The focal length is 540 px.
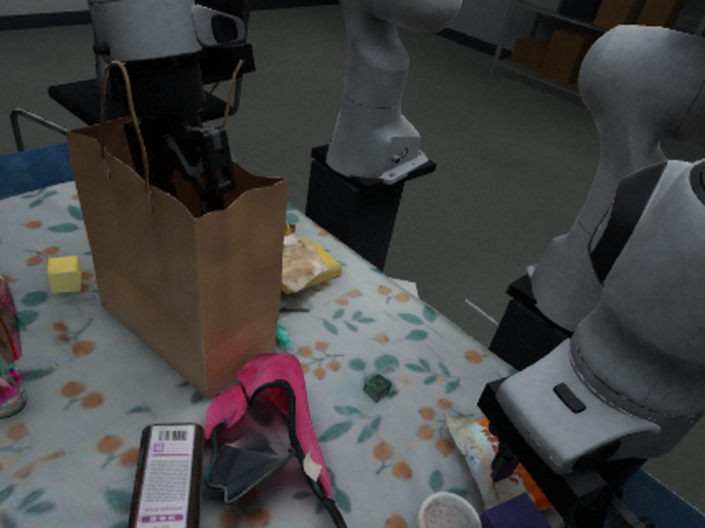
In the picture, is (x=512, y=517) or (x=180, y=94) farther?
(x=512, y=517)

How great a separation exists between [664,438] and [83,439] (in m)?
0.517

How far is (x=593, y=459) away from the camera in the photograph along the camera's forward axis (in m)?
0.339

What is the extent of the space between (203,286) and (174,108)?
163 mm

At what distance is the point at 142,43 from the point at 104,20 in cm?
3.5

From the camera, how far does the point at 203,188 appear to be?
49.6 cm

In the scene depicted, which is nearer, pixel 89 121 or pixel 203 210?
pixel 203 210

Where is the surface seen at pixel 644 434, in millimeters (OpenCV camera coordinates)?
(176, 103, 334)

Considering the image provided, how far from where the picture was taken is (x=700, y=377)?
0.311 m

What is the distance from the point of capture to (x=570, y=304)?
778 mm

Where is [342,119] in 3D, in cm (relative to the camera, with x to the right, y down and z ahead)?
(-2.0, -27.4, 102.1)

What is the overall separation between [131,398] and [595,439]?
47.5 cm

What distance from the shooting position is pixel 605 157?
2.273 feet

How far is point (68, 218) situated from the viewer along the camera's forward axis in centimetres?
82.6

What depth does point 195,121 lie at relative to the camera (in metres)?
0.485

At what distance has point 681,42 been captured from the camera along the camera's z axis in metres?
0.606

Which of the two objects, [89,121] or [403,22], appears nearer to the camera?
[403,22]
